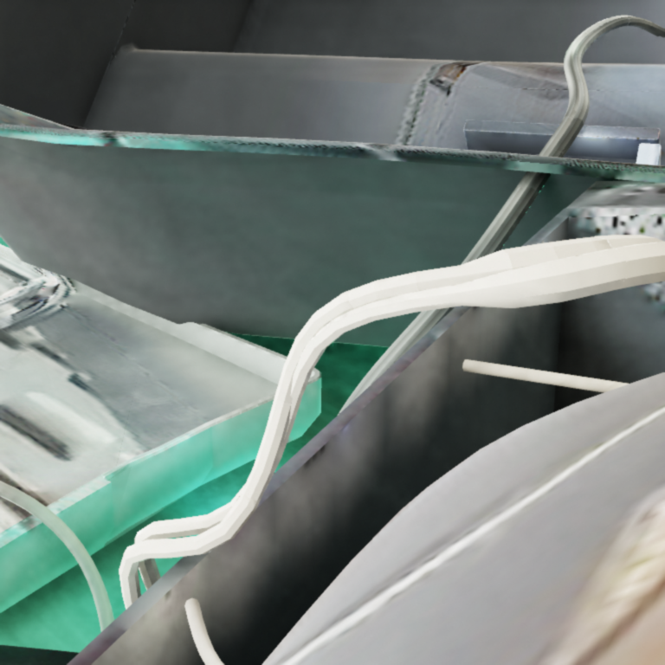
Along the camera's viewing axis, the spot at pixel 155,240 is 17 in out.
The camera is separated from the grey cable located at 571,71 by 16 in.
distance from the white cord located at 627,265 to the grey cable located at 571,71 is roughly 10 in
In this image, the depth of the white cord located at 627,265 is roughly 7 in.
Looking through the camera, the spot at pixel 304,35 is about 28 in away.
